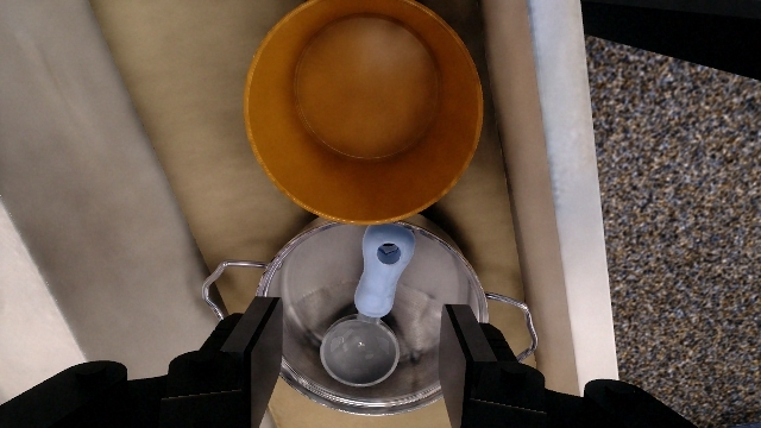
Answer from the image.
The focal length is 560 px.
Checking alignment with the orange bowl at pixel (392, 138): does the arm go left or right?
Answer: Right
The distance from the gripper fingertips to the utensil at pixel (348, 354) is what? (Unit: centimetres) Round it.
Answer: Roughly 13 cm
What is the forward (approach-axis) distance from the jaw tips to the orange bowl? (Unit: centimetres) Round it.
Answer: Roughly 10 cm
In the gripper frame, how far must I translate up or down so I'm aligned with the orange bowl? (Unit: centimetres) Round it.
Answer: Up by 5 cm
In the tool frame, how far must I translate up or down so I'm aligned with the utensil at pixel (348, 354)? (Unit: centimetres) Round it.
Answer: Down by 6 cm
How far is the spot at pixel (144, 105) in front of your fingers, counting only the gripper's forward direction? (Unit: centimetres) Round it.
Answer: Roughly 10 cm
